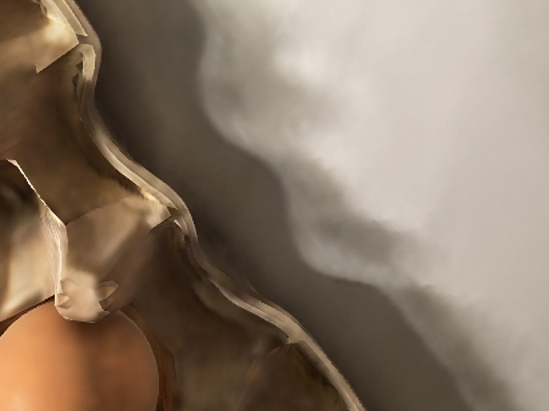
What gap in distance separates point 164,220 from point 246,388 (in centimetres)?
5.2

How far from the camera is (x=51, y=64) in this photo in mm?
186

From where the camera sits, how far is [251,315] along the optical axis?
22.5cm

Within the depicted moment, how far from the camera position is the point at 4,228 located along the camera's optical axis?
0.229 metres

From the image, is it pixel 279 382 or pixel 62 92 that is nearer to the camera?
pixel 62 92

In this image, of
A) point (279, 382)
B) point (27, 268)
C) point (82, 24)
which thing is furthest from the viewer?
point (279, 382)

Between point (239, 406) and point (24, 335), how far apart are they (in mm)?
61

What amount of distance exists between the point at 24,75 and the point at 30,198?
0.058 meters

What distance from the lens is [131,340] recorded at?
200 mm

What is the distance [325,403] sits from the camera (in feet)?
0.810

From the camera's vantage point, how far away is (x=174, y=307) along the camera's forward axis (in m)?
0.218

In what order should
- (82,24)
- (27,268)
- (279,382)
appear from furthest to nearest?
(279,382) → (27,268) → (82,24)

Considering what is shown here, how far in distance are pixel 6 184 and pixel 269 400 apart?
98mm

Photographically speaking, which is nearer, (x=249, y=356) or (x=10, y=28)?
(x=10, y=28)

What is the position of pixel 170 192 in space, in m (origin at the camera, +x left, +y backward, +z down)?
(0.026, -0.204, -0.003)

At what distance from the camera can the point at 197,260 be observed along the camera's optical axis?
0.209 metres

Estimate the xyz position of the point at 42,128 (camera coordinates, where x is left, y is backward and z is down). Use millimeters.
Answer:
(57, -198, -19)

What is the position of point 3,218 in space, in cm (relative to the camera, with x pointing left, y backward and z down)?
(7.8, -23.1, 0.4)

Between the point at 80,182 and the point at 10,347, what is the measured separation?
1.78 inches

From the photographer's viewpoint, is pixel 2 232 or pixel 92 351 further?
pixel 2 232

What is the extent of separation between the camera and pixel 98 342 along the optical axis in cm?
19.1

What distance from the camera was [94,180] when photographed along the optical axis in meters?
0.211

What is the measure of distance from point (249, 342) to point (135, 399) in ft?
0.127
